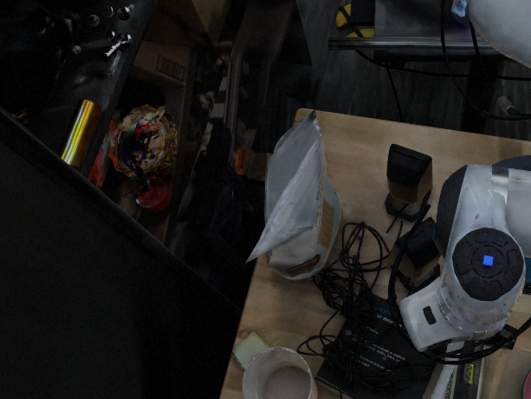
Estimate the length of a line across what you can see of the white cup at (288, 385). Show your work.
Physical size ≈ 10.8 cm
Edges: (241, 385), (316, 385)
Size in the image = 316 - 241 = 75 px
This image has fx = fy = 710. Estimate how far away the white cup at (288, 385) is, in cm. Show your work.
Depth = focal length × physical size / size in the image = 710 × 10.8 / 75 = 102.2 cm
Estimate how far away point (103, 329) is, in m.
1.201
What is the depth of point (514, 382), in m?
1.031
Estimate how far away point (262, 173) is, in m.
1.812
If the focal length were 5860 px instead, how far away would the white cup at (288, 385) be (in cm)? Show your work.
Depth = focal length × physical size / size in the image = 5860 × 10.8 / 75 = 843.8 cm
